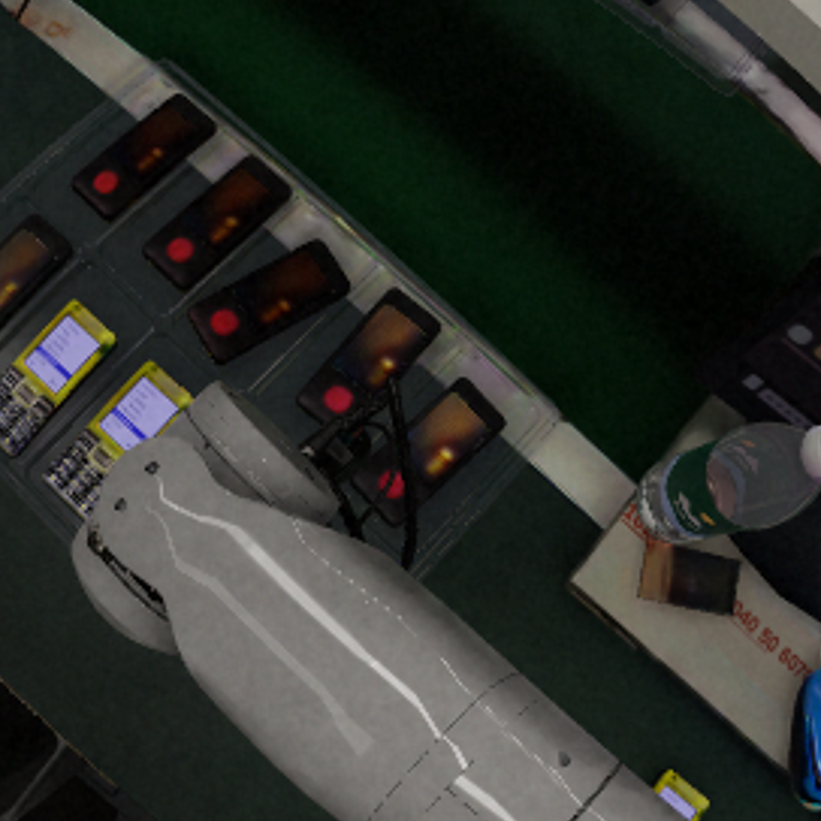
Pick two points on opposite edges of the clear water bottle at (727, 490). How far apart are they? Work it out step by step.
Actual size ≈ 6.5 cm
Opposite edges: (711, 440), (741, 531)
Apparent size = sqrt((741 - 711)^2 + (531 - 440)^2) = 96 px
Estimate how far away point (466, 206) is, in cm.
73.4
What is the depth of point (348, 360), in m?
0.669
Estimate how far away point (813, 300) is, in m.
0.495
